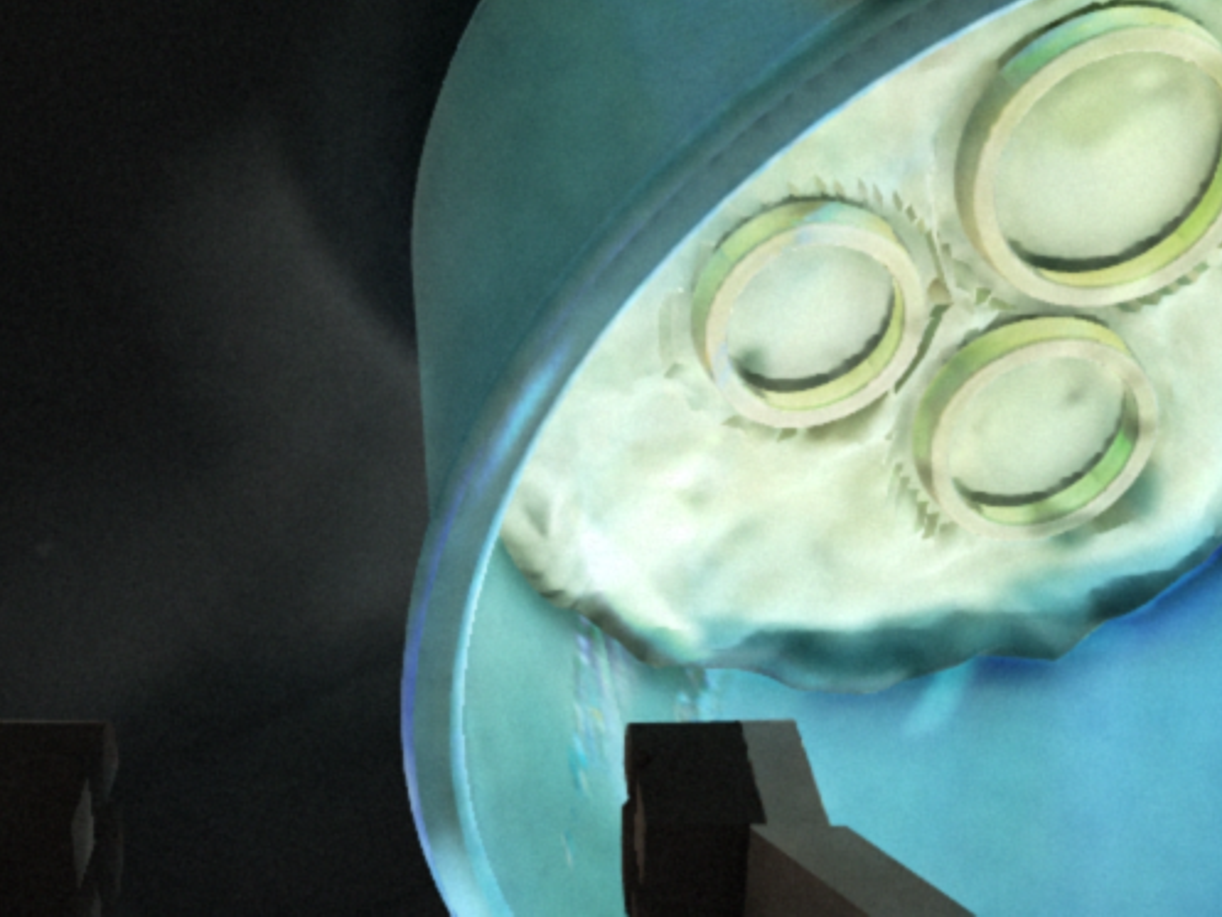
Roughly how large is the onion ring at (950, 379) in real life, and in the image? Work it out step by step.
True size: about 3.5 cm
Edges: (922, 484), (1145, 373)
Size in the image = sqrt((1145 - 922)^2 + (484 - 373)^2) = 249 px
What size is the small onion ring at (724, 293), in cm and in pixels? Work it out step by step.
True size: about 3.1 cm
Edges: (705, 374), (909, 252)
Size in the image = sqrt((909 - 705)^2 + (374 - 252)^2) = 238 px
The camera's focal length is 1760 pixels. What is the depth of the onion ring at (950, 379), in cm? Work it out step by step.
Distance from the camera = focal length * true size / size in the image = 1760 * 3.5 / 249 = 24.7 cm
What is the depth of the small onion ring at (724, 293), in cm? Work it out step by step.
Distance from the camera = focal length * true size / size in the image = 1760 * 3.1 / 238 = 22.9 cm
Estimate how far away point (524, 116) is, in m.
0.20
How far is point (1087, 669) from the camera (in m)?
0.27
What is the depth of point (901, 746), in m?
0.27
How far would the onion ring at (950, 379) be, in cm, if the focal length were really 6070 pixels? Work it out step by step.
Distance from the camera = focal length * true size / size in the image = 6070 * 3.5 / 249 = 85.3 cm
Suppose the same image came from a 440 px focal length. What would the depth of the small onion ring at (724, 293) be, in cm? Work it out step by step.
Distance from the camera = focal length * true size / size in the image = 440 * 3.1 / 238 = 5.7 cm
